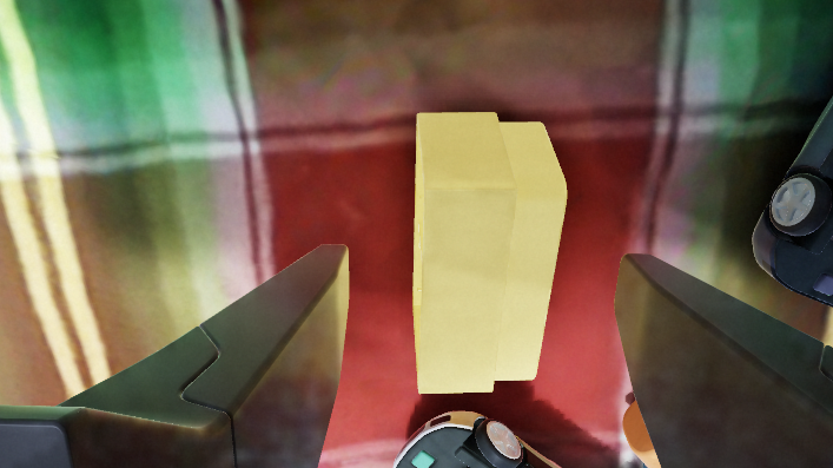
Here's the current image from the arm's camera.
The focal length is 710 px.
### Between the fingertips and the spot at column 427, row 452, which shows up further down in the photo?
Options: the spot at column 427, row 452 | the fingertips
the spot at column 427, row 452

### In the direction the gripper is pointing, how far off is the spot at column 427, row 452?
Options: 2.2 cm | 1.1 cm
1.1 cm

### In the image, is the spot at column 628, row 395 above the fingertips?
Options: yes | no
no

